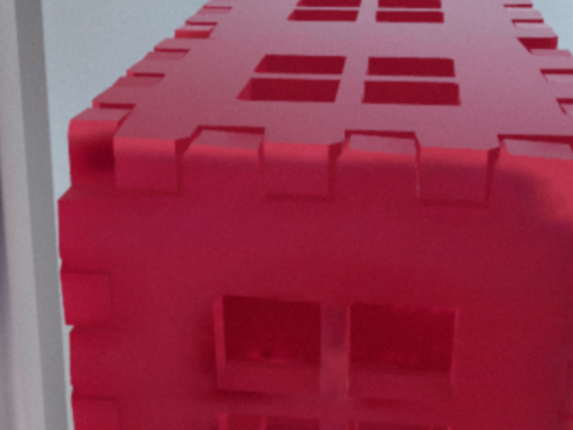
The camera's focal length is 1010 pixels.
In the real scene, the red toy block located at column 461, row 198 and the point at column 493, row 203 are separated by 0.3 cm, point to point.
The red toy block located at column 461, row 198 appears at a camera distance of 9.0 cm.
The camera sees the point at column 83, row 283 at a depth of 9.7 cm.
